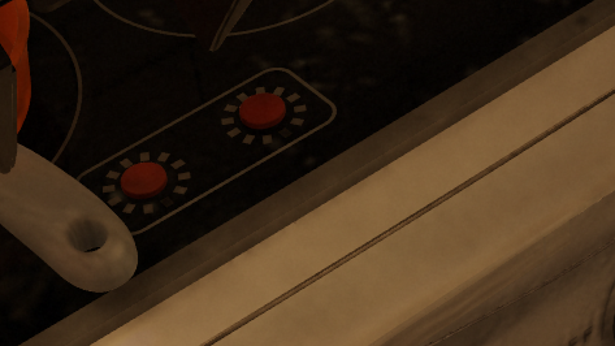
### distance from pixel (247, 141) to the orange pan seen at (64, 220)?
7.6cm

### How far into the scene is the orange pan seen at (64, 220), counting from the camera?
44.8cm

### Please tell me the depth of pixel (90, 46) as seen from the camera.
54.7cm

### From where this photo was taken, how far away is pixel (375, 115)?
51.2cm

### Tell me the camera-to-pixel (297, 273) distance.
48.2cm

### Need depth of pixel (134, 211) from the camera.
49.8cm

